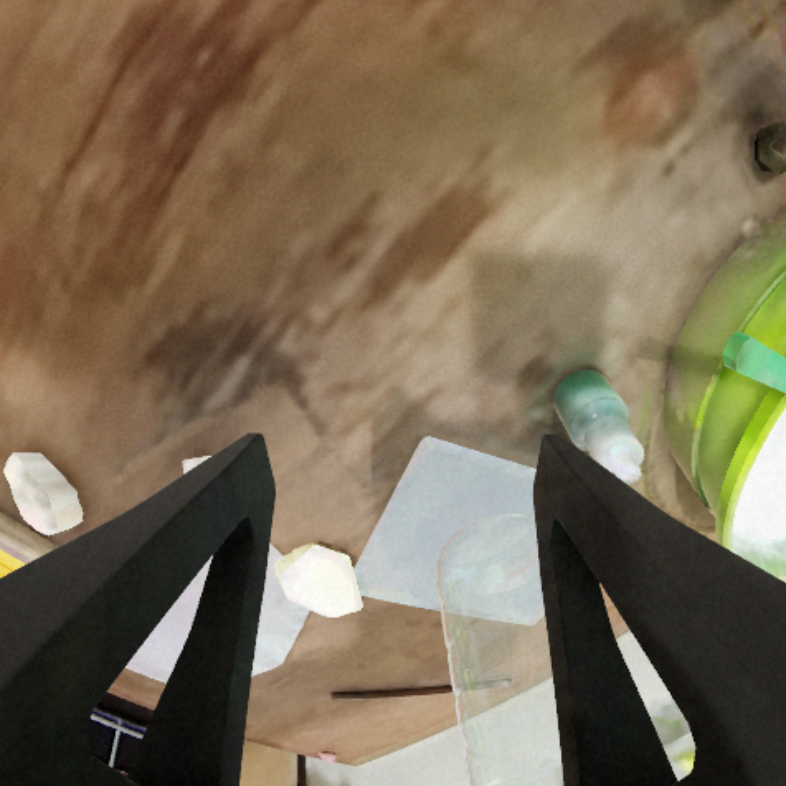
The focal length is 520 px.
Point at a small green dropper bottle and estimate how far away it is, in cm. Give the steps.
Position in the image: (585, 400)
Edges: (563, 424), (614, 389)
Apparent size = √((614 - 563)² + (424 - 389)²) = 62 px
Physical size ≈ 2.3 cm
Distance from the camera = focal length × physical size / apparent size = 520 × 2.3 / 62 = 19.3 cm
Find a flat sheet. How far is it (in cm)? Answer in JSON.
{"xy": [436, 474], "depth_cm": 21.2}
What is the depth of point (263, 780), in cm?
43.6
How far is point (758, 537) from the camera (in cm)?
20.1
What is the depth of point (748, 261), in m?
0.162
